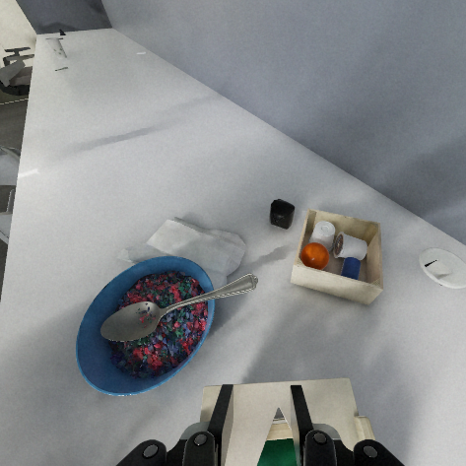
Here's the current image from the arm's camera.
Which direction, left or right, aligns the end effector with the cup at x=351, y=245?
right
Report the distance the cup at x=351, y=245 lies ahead of the fingertips along the gripper's heading. (Unit: inches) Digits only.
9.2
How much reach is still needed along the approach axis to get level with the metal utensil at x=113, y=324 in inches? Digits only.
6.5
